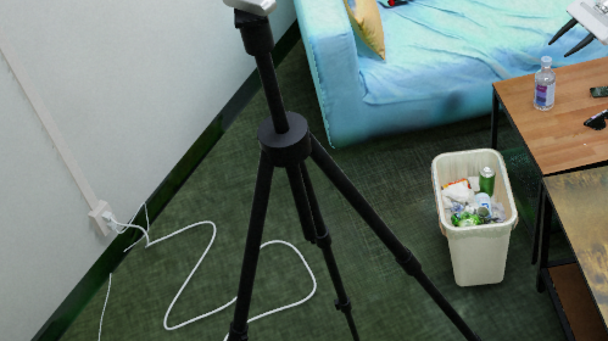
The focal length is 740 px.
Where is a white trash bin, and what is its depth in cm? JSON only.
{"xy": [486, 263], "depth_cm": 243.1}
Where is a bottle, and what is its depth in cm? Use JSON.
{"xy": [547, 83], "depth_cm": 236.2}
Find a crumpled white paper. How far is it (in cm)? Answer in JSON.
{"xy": [447, 193], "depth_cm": 242.9}
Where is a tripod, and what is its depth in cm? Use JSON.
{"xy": [251, 7], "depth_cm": 108.3}
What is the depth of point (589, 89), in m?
2.494
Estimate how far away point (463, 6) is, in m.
2.984
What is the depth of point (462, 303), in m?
2.495
